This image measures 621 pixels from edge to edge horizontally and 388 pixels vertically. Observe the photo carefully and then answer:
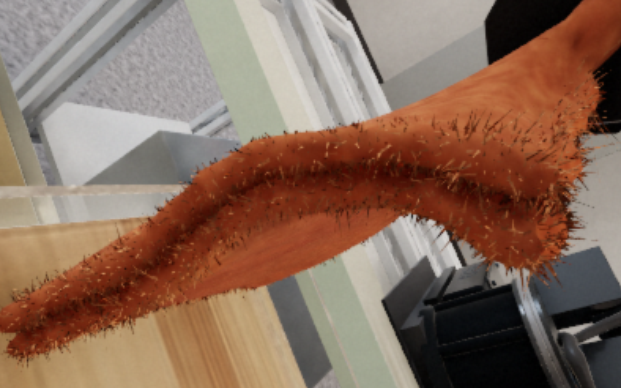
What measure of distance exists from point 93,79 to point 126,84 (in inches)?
4.02

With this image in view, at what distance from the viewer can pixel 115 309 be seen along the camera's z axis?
0.067m

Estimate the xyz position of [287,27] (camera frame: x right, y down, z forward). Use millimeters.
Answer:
(-30, -197, 562)

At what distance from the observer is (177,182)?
0.499 metres

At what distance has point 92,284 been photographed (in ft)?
0.225

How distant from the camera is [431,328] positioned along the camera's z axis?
35.1cm

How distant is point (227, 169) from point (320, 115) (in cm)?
49.6

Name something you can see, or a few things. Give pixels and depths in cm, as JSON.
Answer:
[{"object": "orange cloth", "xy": [349, 180], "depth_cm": 5.6}]

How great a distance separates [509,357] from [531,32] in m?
0.286

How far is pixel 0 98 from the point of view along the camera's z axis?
0.224 meters

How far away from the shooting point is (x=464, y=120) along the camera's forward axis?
5.5 centimetres

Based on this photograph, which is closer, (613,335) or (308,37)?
(613,335)

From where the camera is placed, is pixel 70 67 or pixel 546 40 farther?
pixel 70 67

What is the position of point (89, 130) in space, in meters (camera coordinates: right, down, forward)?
(-0.318, -0.092, 0.627)

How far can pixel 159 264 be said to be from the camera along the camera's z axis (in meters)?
0.065

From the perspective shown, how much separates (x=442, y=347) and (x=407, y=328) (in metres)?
0.027

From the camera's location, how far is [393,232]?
0.519m

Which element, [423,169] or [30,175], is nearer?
[423,169]
